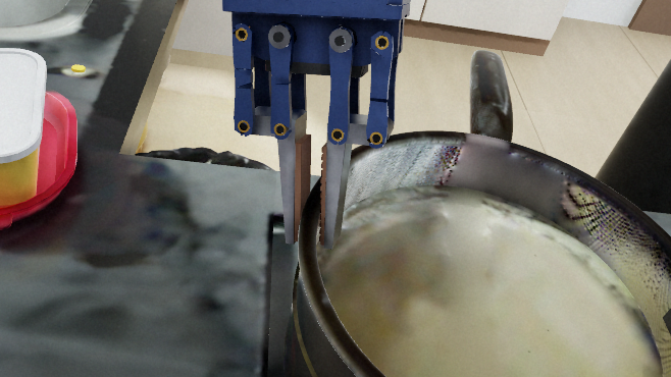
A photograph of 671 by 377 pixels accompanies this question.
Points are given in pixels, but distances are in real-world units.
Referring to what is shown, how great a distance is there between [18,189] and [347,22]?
0.25 m

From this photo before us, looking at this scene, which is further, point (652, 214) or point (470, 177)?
point (652, 214)

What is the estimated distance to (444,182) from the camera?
401mm

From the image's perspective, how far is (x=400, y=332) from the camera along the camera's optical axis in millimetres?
308

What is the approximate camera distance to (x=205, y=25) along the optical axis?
2123 mm

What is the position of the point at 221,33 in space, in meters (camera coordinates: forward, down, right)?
(2.144, -0.566, -0.414)

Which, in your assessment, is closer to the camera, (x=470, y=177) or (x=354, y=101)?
(x=354, y=101)

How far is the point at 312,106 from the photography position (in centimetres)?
206.9

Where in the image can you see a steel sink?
(71, 15)

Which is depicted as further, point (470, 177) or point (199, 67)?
point (199, 67)

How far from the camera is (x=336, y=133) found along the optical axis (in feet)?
0.91

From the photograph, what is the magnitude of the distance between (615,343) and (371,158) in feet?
0.57

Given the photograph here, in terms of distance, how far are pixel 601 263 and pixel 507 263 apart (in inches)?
2.58

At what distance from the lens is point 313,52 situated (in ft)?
0.89

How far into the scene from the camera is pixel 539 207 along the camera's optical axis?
1.296ft

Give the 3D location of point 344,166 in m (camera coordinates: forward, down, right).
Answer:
(0.290, -0.011, 0.004)

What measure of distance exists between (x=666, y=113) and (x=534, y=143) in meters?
1.50

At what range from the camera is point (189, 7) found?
2.07 m
